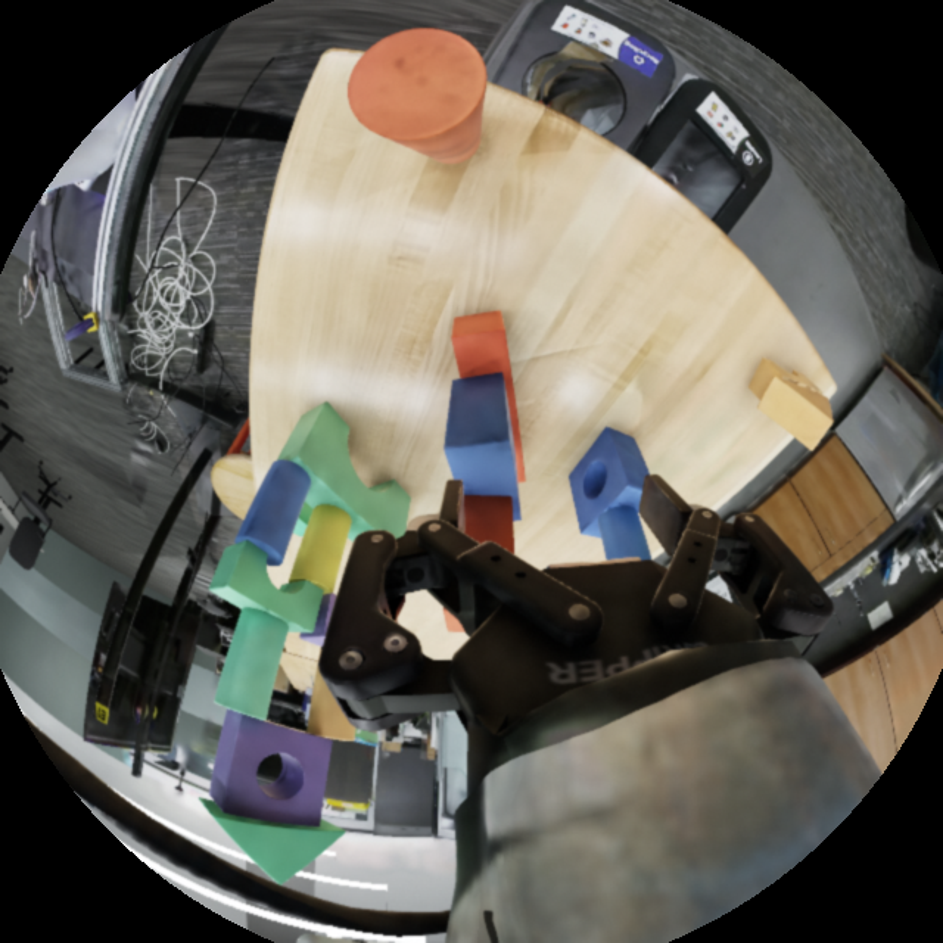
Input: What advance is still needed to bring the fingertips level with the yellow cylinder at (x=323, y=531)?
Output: about 70 mm
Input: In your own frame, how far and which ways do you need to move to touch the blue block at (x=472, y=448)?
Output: left by 39 mm; up by 7 mm; forward by 27 mm
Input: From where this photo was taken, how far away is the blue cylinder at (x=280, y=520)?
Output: about 221 mm
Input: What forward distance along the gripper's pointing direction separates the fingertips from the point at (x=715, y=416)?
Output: about 152 mm
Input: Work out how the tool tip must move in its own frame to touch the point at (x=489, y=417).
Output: left by 29 mm; up by 19 mm; forward by 46 mm
